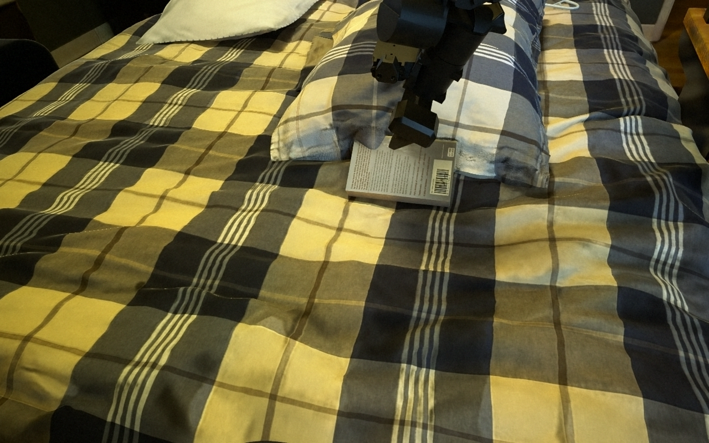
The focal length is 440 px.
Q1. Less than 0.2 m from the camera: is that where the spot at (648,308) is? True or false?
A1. false

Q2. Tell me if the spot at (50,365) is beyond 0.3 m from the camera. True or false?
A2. true

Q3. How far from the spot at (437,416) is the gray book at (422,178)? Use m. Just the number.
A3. 0.375

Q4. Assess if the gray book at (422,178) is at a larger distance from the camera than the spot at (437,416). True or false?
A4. true

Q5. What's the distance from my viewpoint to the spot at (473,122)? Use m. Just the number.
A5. 0.715

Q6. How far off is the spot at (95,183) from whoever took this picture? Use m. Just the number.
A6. 0.751

